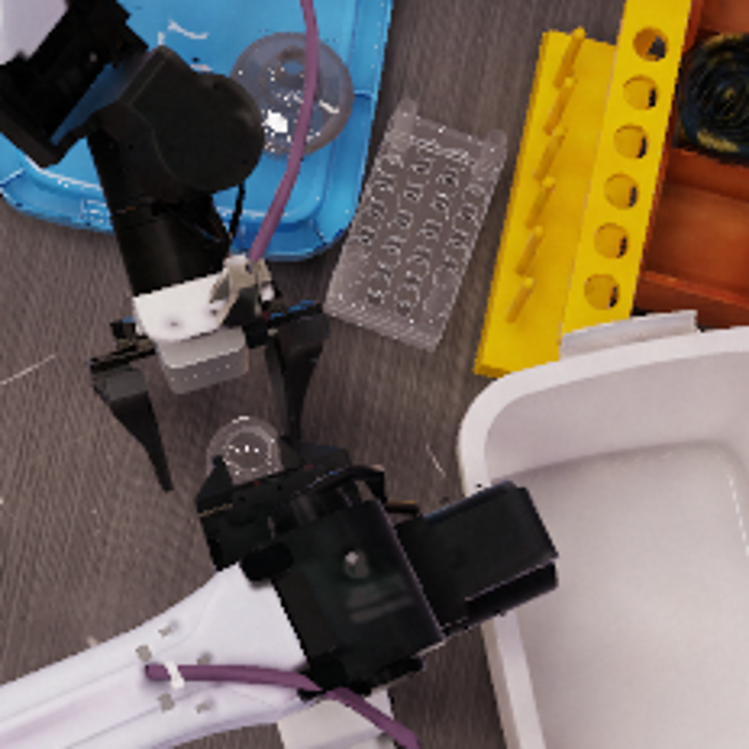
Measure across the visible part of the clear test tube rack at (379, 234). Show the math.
Physical size ≈ 13.6 cm
Edge pixels: (377, 331), (451, 129)
Size in the image = √((451 - 377)² + (331 - 129)²) = 215 px
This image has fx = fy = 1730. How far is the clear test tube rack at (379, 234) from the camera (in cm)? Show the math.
Depth = focal length · physical size / size in the image = 1730 · 13.6 / 215 = 109.4 cm
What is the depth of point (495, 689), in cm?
105.8
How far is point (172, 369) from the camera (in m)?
0.85
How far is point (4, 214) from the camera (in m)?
1.09
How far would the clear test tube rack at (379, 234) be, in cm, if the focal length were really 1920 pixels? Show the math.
Depth = focal length · physical size / size in the image = 1920 · 13.6 / 215 = 121.5 cm
